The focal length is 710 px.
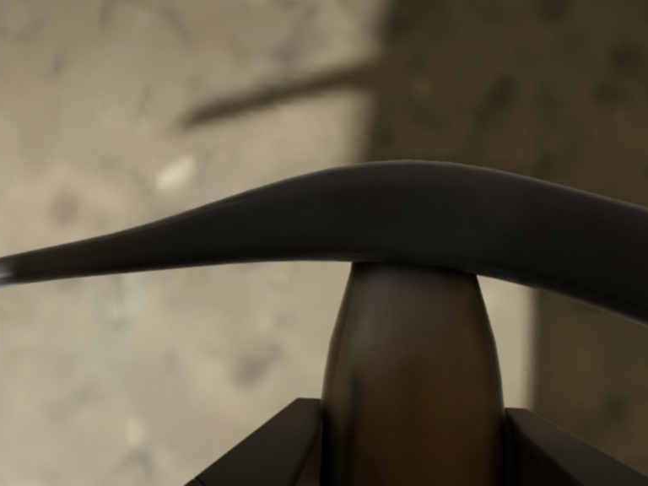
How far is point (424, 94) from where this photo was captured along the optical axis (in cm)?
19.2

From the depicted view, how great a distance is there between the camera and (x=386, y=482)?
9.4cm

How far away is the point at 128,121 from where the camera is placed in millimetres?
193

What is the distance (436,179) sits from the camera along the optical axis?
9.6cm

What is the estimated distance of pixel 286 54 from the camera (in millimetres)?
193

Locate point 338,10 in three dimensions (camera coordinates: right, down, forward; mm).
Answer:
(4, -63, 193)

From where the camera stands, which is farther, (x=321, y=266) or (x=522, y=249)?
(x=321, y=266)

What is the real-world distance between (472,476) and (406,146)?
0.112 m

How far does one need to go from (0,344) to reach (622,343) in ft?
0.545

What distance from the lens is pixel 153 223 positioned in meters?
0.101

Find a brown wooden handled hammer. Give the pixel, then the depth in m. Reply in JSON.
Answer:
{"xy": [441, 423], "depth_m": 0.095}

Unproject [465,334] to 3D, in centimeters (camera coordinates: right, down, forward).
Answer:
(1.9, 1.2, 9.7)

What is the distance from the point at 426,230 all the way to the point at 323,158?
9.9 cm

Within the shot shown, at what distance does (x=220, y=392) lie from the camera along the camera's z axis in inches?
7.51

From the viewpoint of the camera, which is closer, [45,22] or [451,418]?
[451,418]

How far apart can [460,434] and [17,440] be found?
14.2cm

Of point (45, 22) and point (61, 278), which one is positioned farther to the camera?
point (45, 22)

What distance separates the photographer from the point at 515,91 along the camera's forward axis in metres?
0.191
